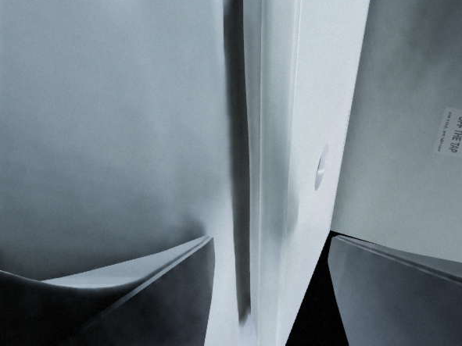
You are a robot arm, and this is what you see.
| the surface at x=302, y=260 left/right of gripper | Right. |
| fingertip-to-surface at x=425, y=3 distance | 12 centimeters. |
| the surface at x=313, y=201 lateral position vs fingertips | Right by 2 centimeters. |
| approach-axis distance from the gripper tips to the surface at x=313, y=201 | 4 centimeters. |
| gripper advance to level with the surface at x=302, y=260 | 3 centimeters. |
